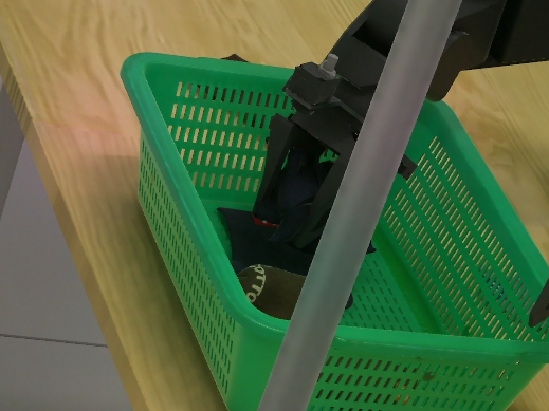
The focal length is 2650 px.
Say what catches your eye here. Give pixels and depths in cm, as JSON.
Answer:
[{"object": "green plastic basket", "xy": [409, 341], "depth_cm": 178.7}]

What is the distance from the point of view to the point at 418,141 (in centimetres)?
210.1

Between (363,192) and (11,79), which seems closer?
(363,192)

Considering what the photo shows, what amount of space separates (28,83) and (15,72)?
0.71 inches

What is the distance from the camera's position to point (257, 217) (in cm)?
196.4

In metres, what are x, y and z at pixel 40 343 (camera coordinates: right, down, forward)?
(-0.280, 0.166, 3.181)

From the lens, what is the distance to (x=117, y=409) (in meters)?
3.115

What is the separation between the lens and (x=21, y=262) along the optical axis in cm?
331.9

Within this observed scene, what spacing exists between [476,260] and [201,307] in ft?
0.761

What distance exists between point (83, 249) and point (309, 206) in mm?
173

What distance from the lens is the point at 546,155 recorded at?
2330mm

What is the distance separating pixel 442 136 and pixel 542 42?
0.356ft

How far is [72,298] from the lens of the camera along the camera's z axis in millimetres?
3285

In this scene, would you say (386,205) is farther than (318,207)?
Yes

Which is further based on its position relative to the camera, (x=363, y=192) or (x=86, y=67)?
(x=86, y=67)

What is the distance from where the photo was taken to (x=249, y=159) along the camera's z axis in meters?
2.074

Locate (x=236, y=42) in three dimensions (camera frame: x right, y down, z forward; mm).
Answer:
(-33, -143, 2334)

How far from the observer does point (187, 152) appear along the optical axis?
80.87 inches
